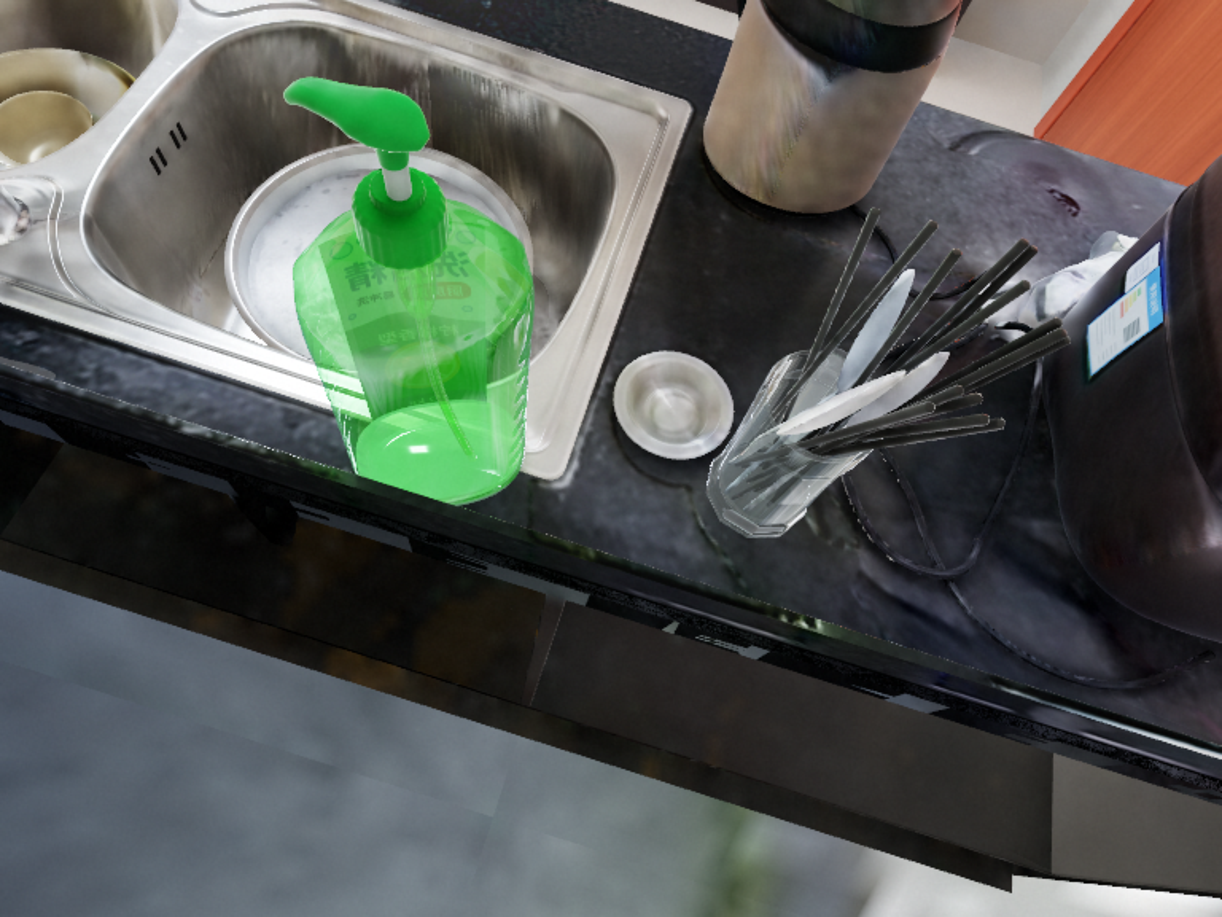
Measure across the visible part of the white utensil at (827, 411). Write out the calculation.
Actual size ≈ 6.1 cm
Opposite edges: (780, 434), (903, 376)
Size in pixels = sqrt((903 - 780)^2 + (434 - 376)^2) = 136 px
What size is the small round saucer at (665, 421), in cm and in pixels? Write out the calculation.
Actual size ≈ 8.7 cm
Opposite edges: (614, 405), (733, 405)
Size in pixels = 733 - 614 = 119 px
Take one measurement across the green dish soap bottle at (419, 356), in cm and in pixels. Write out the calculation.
Actual size ≈ 9.8 cm
Opposite edges: (316, 368), (531, 343)
Size in pixels = sqrt((531 - 316)^2 + (368 - 343)^2) = 216 px
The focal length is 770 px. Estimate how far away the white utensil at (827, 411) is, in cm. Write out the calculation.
Depth = focal length * actual size / size in pixels = 770 * 6.1 / 136 = 34.5 cm
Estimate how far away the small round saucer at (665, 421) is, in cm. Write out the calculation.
Depth = focal length * actual size / size in pixels = 770 * 8.7 / 119 = 56.3 cm
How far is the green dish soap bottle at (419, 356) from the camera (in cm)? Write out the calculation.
Depth = focal length * actual size / size in pixels = 770 * 9.8 / 216 = 34.9 cm
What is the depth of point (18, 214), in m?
0.551
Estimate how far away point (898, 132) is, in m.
0.595
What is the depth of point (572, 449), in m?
0.538
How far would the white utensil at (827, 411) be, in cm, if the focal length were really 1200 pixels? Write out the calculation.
Depth = focal length * actual size / size in pixels = 1200 * 6.1 / 136 = 53.8 cm
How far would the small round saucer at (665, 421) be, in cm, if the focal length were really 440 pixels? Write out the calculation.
Depth = focal length * actual size / size in pixels = 440 * 8.7 / 119 = 32.2 cm
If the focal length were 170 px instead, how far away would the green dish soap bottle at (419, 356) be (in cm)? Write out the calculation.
Depth = focal length * actual size / size in pixels = 170 * 9.8 / 216 = 7.7 cm
